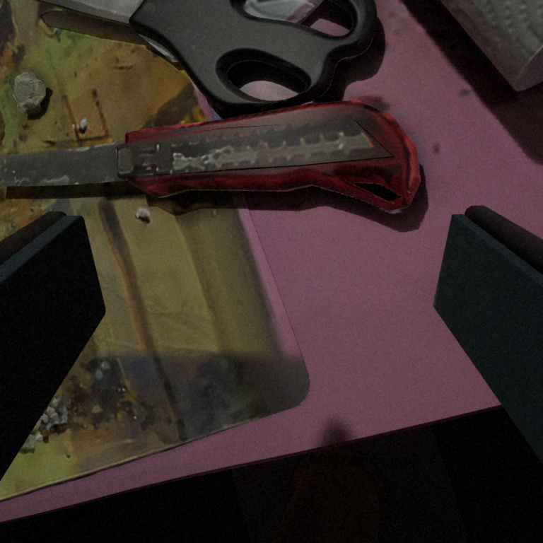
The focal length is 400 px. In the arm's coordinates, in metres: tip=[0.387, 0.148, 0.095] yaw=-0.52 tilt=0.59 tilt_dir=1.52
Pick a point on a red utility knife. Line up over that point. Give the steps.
Red utility knife: at (274, 149)
Where the gripper would land: (334, 274)
Error right in the image ≈ -0.021 m
Error up in the image ≈ 0.053 m
Image right, in the arm's axes = (cos(yaw), sin(yaw)) = (cos(-0.52), sin(-0.52)) = (0.868, -0.497)
Image up, in the arm's axes = (-sin(yaw), cos(yaw)) = (0.497, 0.868)
Move = error right · image right + error up · image up = -0.021 · (0.868, -0.497) + 0.053 · (0.497, 0.868) = (0.008, 0.056) m
Goal = tip + move = (0.387, 0.148) + (0.008, 0.056) = (0.395, 0.204) m
Length of the move = √(0.008² + 0.056²) = 0.057 m
Lined up before the move (within 0.02 m)? 0.057 ≥ 0.02, so no
